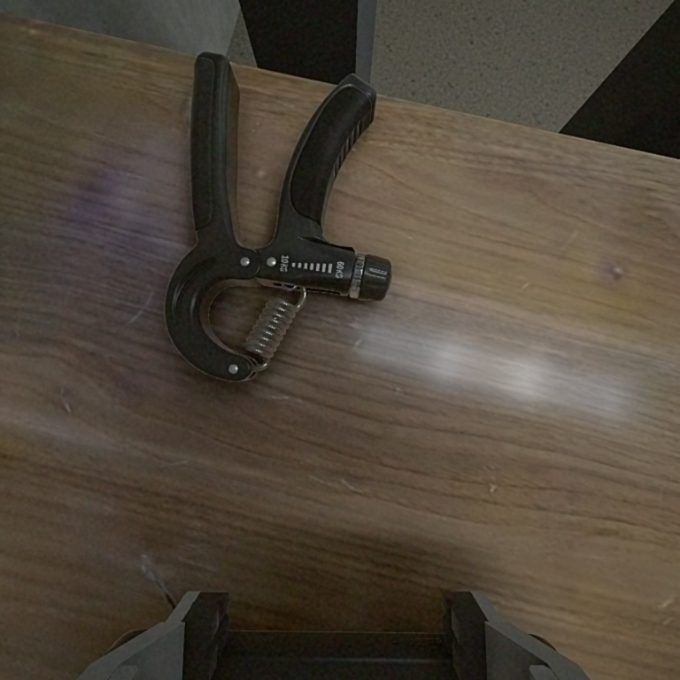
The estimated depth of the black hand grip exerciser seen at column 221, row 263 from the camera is 14.7 centimeters.
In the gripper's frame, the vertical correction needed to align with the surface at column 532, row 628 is 2.7 centimeters down.
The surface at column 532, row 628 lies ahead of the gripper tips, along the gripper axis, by 2.8 centimeters.
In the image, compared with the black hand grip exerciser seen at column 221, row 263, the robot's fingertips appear lower.
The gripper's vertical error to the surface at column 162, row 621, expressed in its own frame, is 2.5 centimeters down.
